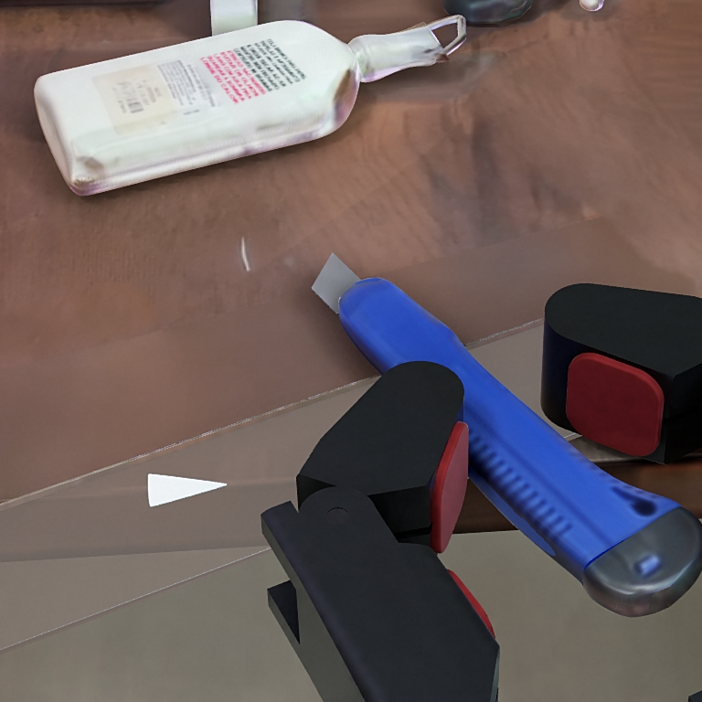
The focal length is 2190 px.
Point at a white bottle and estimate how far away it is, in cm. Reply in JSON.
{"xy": [276, 89], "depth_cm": 73.9}
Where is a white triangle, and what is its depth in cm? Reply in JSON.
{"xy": [157, 486], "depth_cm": 64.1}
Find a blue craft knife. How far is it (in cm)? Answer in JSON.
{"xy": [553, 480], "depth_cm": 63.3}
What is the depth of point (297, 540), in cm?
57.8
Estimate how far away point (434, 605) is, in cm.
56.3
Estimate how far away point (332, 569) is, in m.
0.57
